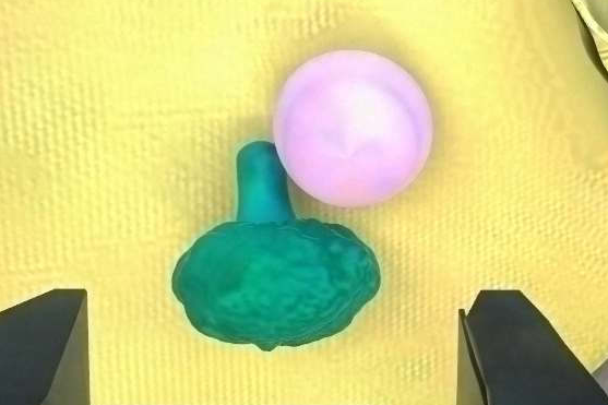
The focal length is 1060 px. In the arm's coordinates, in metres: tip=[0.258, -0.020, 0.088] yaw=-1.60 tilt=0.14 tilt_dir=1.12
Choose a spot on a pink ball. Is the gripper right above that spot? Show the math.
Pink ball: at (331, 102)
Spot straight below the gripper: (342, 112)
Offset right in the image ≈ -0.003 m
Offset up in the image ≈ 0.002 m
Image right, in the arm's axes = (cos(yaw), sin(yaw)) = (cos(-1.60), sin(-1.60)) = (-0.029, -1.000)
Image up, in the arm's axes = (-sin(yaw), cos(yaw)) = (1.000, -0.029)
Move = offset right × image right + offset up × image up = -0.003 × (-0.029, -1.000) + 0.002 × (1.000, -0.029) = (0.002, 0.003) m
Goal = tip + move = (0.258, -0.020) + (0.002, 0.003) = (0.260, -0.017) m
Length of the move = √(0.002² + 0.003²) = 0.004 m
Lined up (within 0.02 m)? 0.004 < 0.02, so yes
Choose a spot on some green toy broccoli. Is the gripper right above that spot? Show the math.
Green toy broccoli: at (277, 295)
Spot straight below the gripper: (342, 112)
Offset right in the image ≈ -0.015 m
Offset up in the image ≈ -0.045 m
Image right, in the arm's axes = (cos(yaw), sin(yaw)) = (cos(-1.60), sin(-1.60)) = (-0.029, -1.000)
Image up, in the arm's axes = (-sin(yaw), cos(yaw)) = (1.000, -0.029)
Move = offset right × image right + offset up × image up = -0.015 × (-0.029, -1.000) + (-0.045) × (1.000, -0.029) = (-0.045, 0.016) m
Goal = tip + move = (0.258, -0.020) + (-0.045, 0.016) = (0.213, -0.004) m
Length of the move = √((-0.045)² + 0.016²) = 0.048 m
Lined up (within 0.02 m)? 0.048 ≥ 0.02, so no
